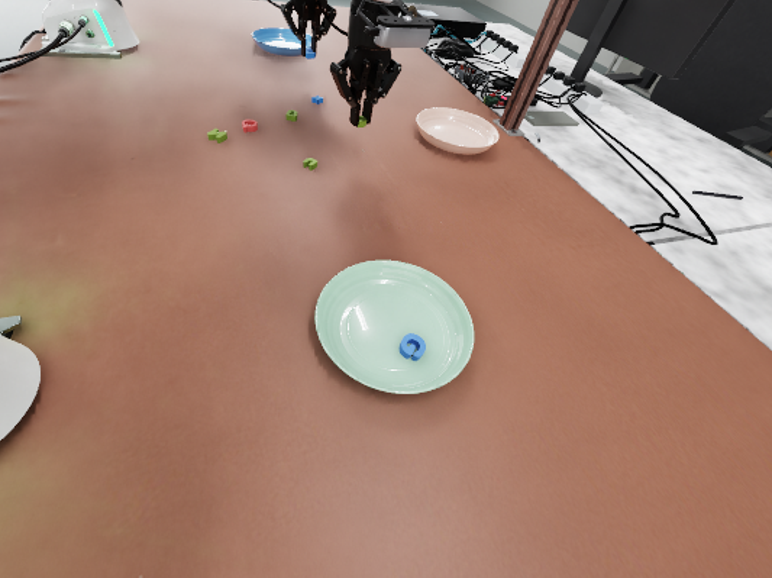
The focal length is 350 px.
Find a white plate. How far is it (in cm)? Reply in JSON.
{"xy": [478, 132], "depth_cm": 87.6}
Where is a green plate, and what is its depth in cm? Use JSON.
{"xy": [387, 300], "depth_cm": 48.1}
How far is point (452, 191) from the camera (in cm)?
69.3
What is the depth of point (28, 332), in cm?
39.2
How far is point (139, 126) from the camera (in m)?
0.703
